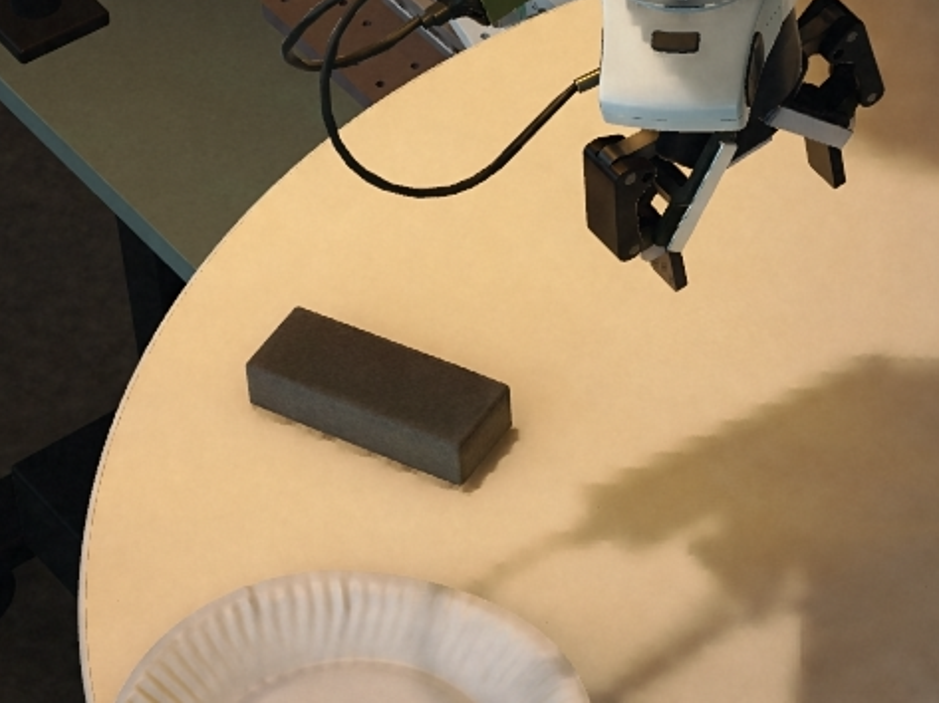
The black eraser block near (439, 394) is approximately 0.06 m in width.
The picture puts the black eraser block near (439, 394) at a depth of 2.24 m.
